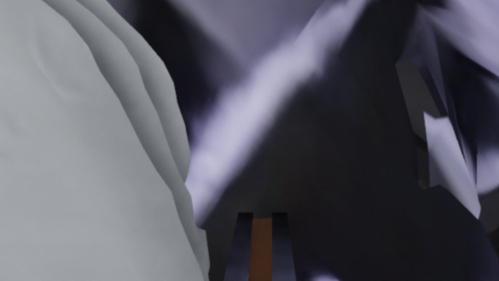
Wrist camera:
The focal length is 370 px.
**You're trying to reach the spot at (x=492, y=121). Move left or right? Answer in a sentence.**
Pretty sure it's right.

**To get the tool pointing straight at the spot at (x=462, y=93), which way do I go and by how much? Answer in a sentence.**
The offset is 71 millimetres right and 22 millimetres up.

**Along the line the hand is pointing, how far ahead of the fingertips does the spot at (x=492, y=121) lie? Tell me briefly.**
About 44 millimetres along the axis.

**Using the camera on my hand, how far up or down is the spot at (x=492, y=121) from where I point? Tell me briefly.**
Looks like 14 millimetres up.

